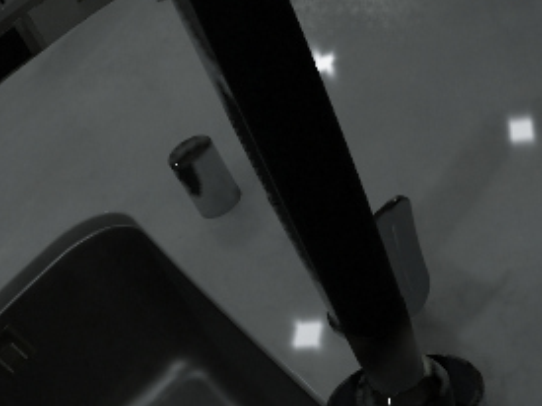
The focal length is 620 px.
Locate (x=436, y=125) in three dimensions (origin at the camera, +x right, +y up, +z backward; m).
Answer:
(0.143, 0.070, -0.527)

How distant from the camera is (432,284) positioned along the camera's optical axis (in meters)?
0.400

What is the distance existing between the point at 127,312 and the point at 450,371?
2.112 ft

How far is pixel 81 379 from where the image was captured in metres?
0.726

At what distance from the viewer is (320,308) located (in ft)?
1.401

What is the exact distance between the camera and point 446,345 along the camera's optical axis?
0.360 metres

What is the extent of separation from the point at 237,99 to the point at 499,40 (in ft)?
1.910

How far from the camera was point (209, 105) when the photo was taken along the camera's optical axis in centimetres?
73.4

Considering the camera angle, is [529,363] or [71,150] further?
[71,150]

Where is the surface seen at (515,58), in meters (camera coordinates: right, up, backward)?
(0.231, 0.146, -0.559)

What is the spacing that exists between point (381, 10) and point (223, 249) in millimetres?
400

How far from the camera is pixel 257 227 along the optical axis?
0.523 m

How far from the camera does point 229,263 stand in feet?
1.656

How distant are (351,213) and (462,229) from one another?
0.356 meters

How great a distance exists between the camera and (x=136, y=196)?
0.651m

